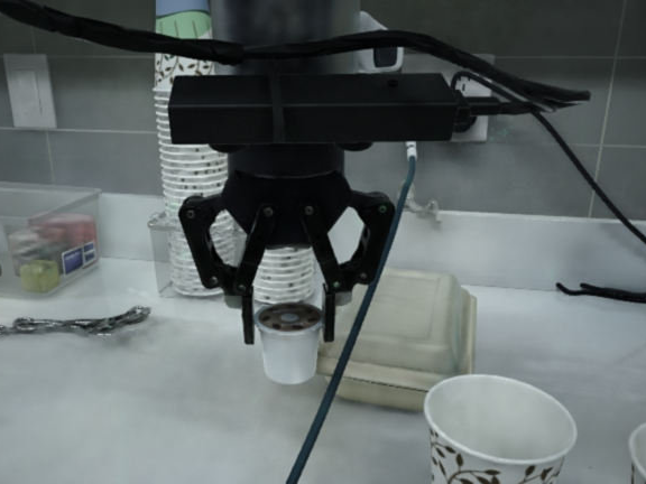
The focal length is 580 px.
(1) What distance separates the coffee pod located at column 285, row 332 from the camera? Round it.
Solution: 0.39 m
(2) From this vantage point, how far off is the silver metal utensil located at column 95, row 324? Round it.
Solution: 0.69 m
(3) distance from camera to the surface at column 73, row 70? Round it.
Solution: 0.86 m
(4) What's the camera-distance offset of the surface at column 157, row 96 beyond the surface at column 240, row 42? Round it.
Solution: 0.40 m
